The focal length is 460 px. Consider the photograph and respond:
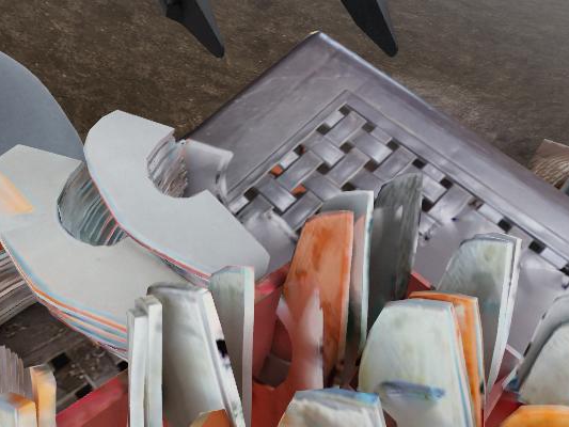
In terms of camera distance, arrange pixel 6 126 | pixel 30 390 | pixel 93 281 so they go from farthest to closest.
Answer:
pixel 6 126, pixel 30 390, pixel 93 281

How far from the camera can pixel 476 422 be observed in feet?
0.73

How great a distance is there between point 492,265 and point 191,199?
198mm

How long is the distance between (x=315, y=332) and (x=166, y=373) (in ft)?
0.27

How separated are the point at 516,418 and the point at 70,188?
30.5 cm

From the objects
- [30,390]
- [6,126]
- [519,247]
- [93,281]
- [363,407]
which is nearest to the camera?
[363,407]

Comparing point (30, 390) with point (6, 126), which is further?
point (6, 126)

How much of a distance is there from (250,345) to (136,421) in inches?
1.99

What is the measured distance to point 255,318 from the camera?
280 mm

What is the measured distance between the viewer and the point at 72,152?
666 millimetres

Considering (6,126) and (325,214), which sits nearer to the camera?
(325,214)

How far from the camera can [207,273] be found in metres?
0.28

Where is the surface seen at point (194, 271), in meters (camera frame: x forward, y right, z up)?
(0.281, -0.054, -0.035)

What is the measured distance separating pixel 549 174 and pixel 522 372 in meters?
0.96

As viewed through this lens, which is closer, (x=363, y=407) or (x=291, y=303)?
(x=363, y=407)

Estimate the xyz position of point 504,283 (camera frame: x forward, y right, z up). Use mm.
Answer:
(240, 118, -37)

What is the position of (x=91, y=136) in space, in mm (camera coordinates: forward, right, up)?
(340, -140, 56)

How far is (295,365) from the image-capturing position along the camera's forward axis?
26.3cm

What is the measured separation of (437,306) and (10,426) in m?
0.16

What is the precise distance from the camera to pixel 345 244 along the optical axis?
0.22 metres

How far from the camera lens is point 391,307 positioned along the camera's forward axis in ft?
0.69

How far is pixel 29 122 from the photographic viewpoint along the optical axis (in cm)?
66.1

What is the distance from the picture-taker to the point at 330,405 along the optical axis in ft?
0.54
